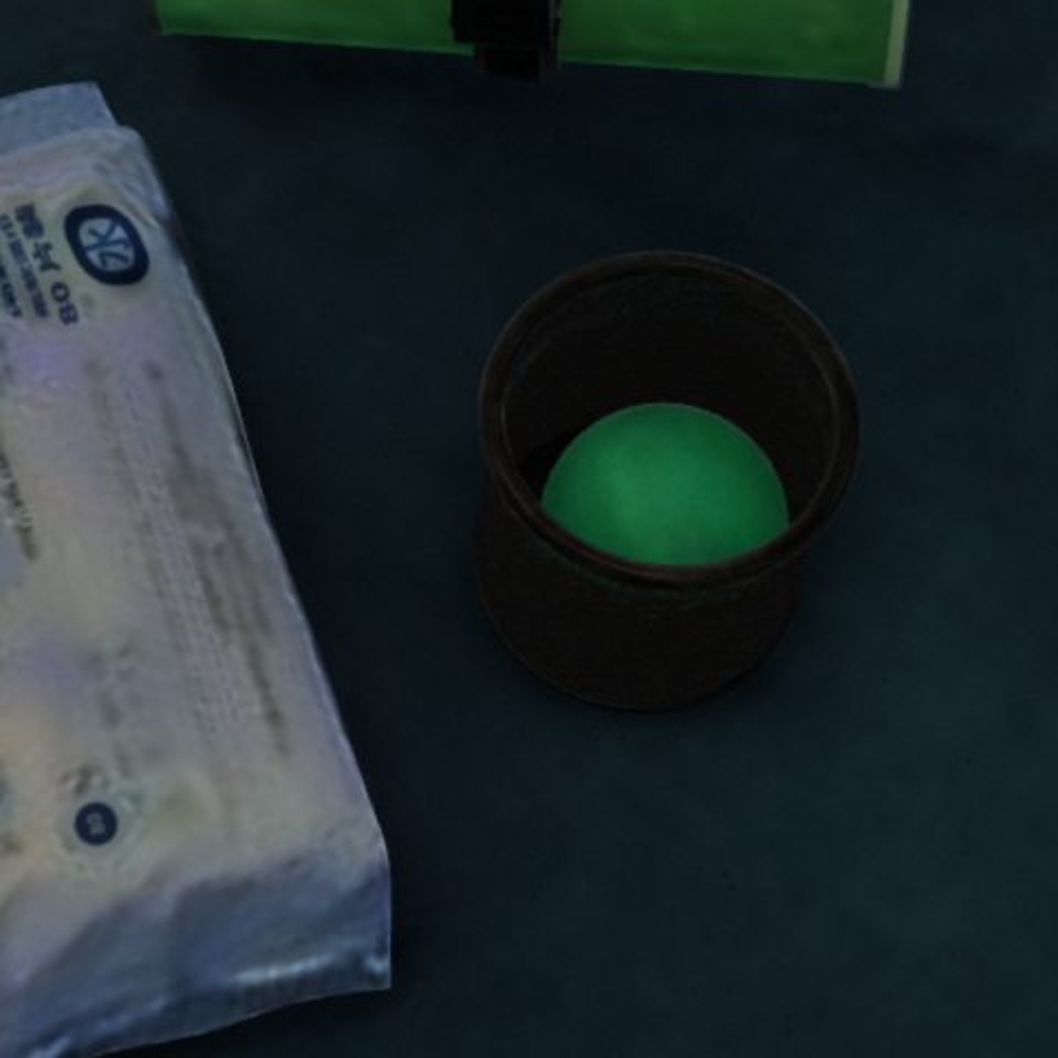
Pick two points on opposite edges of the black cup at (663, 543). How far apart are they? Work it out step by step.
Actual size ≈ 12.1 cm
Edges: (656, 713), (677, 251)
Size in the image = sqrt((677 - 656)^2 + (713 - 251)^2) = 462 px
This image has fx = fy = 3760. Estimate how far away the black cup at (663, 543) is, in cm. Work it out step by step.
Distance from the camera = focal length * actual size / size in the image = 3760 * 12.1 / 462 = 98.5 cm
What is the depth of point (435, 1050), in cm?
92.8
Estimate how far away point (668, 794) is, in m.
0.958
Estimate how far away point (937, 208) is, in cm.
103.4
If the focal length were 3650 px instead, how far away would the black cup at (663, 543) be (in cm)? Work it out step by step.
Distance from the camera = focal length * actual size / size in the image = 3650 * 12.1 / 462 = 95.6 cm
